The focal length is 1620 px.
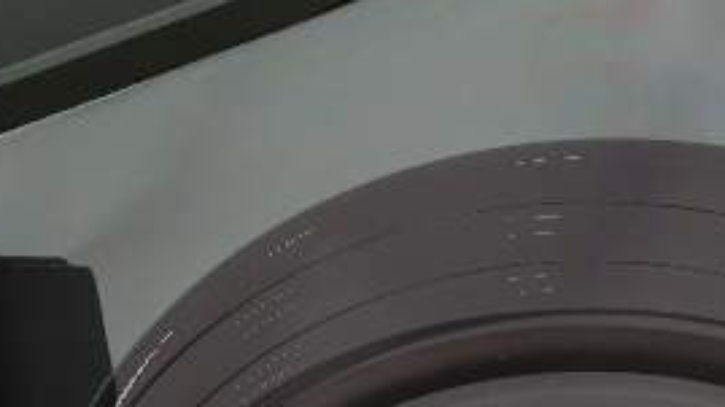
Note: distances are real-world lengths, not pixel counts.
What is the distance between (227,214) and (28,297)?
30.0 centimetres

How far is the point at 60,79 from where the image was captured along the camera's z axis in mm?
1423

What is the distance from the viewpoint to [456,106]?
408 millimetres

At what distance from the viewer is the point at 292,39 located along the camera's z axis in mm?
423

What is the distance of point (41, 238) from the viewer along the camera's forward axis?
0.37 metres

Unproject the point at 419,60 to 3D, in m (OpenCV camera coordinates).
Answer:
(0.015, -0.037, 0.420)

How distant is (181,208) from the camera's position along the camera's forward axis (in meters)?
0.38

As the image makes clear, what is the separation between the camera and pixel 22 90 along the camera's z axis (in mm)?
1406

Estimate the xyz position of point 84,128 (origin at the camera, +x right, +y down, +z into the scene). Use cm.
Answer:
(-6.7, -1.8, 39.5)

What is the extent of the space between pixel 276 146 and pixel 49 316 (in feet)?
1.03

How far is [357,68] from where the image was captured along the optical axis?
0.42 metres

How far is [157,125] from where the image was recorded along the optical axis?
0.40 metres

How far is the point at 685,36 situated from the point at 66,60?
1041mm

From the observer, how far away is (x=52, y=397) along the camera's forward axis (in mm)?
83

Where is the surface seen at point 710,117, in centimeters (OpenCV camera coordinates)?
(9.0, -2.2, 41.1)

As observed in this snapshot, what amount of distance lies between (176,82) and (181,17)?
42.04 inches
